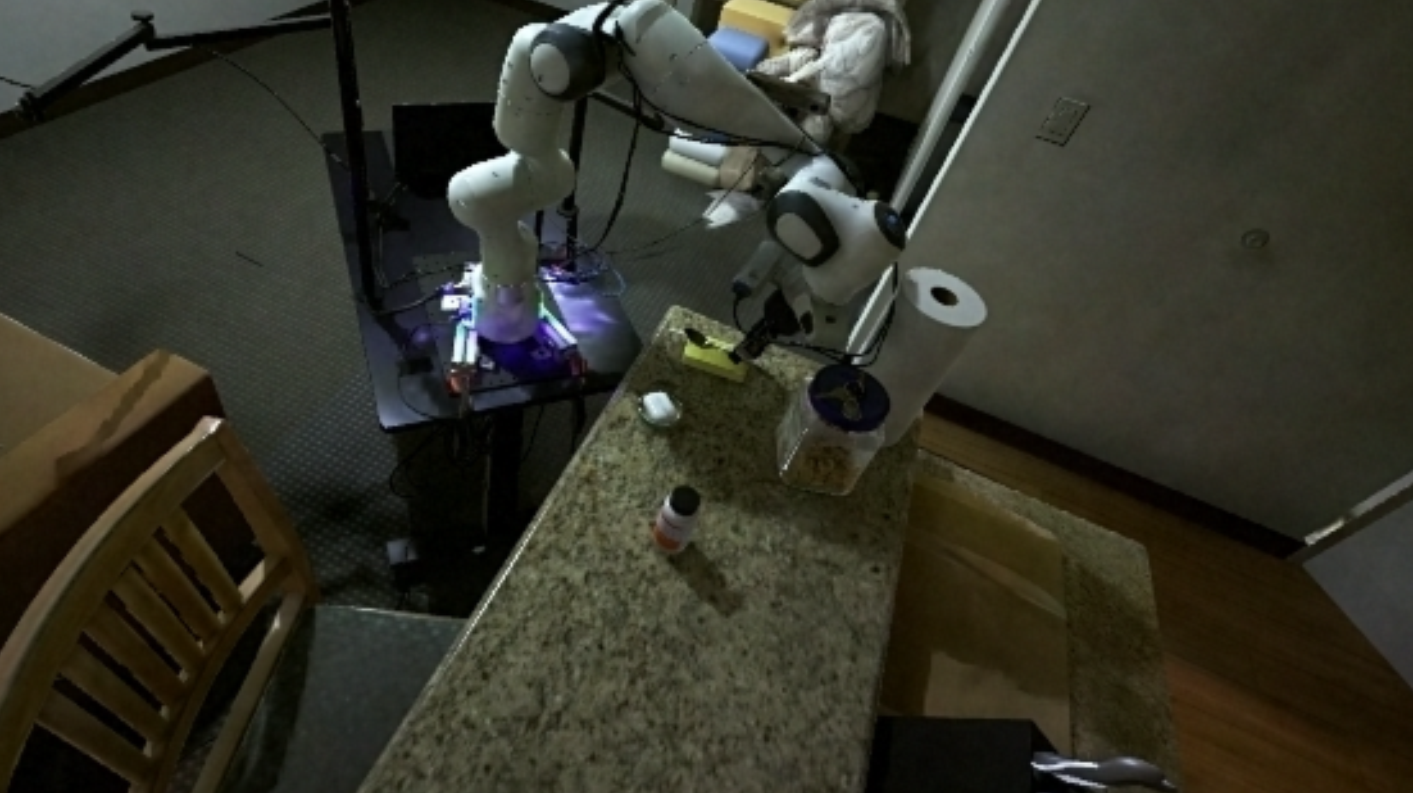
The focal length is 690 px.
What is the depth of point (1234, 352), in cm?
207.8
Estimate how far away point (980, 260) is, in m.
2.23
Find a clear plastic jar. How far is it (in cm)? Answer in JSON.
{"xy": [816, 452], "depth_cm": 101.4}
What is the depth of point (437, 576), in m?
1.90
